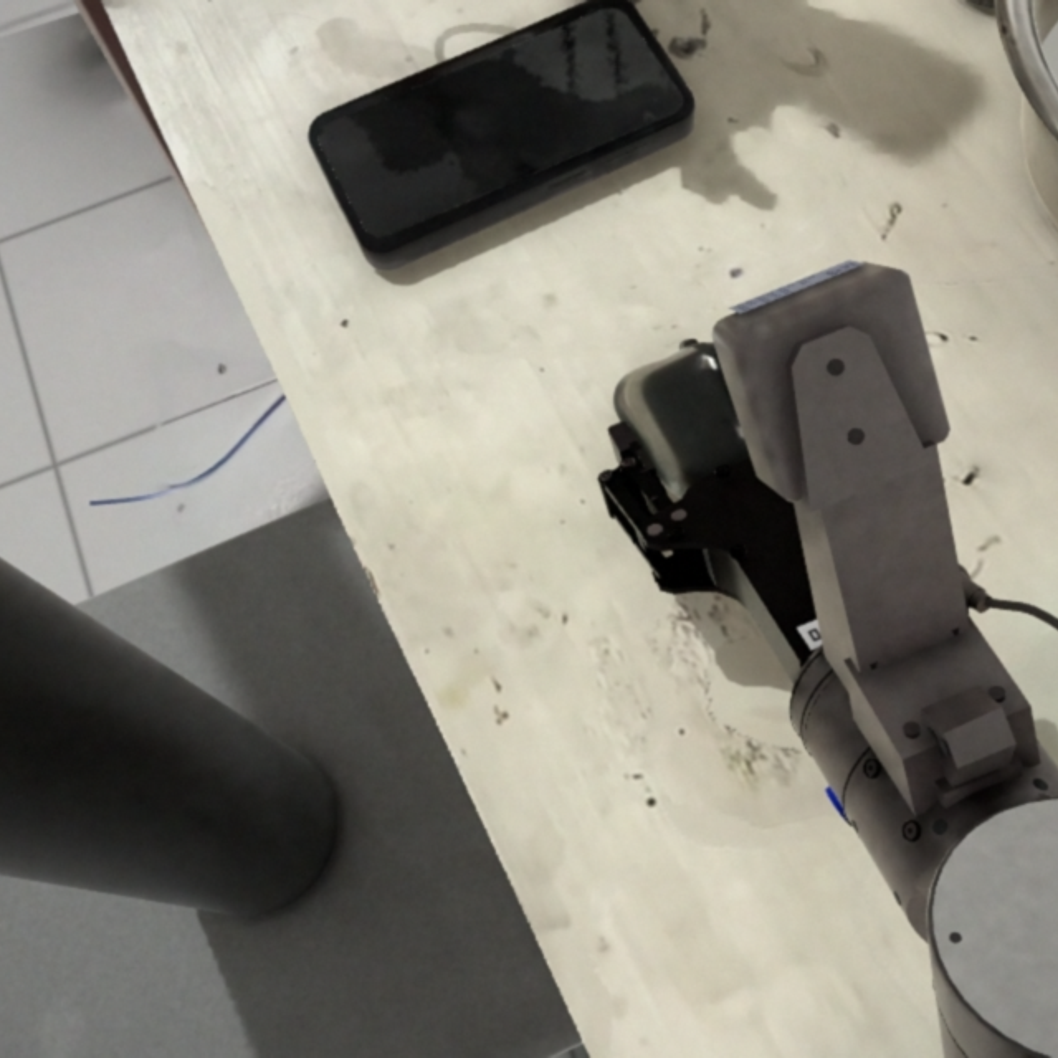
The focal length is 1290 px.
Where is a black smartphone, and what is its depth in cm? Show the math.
Location: (624, 98)
Opposite edges: (336, 201), (665, 53)
Apparent size = √((665 − 336)² + (201 − 53)²) = 361 px
Real size ≈ 16.4 cm
Distance = focal length × real size / apparent size = 1290 × 16.4 / 361 = 58.6 cm
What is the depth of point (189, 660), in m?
1.038
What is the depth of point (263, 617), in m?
1.045
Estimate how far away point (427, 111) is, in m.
0.582
